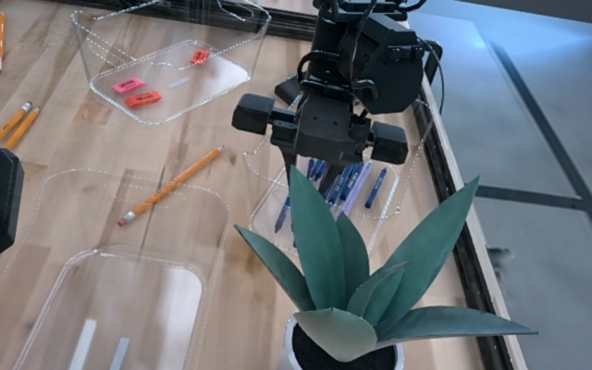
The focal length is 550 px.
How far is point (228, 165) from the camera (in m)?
0.71
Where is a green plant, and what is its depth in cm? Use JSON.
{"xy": [339, 334], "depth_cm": 31.7}
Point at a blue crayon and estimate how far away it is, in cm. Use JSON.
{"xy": [380, 177], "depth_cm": 72.5}
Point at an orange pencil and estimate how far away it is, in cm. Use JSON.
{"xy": [189, 172], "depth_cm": 67.6}
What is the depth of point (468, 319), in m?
0.37
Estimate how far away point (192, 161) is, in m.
0.70
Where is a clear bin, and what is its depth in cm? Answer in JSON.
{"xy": [160, 35], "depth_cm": 86.8}
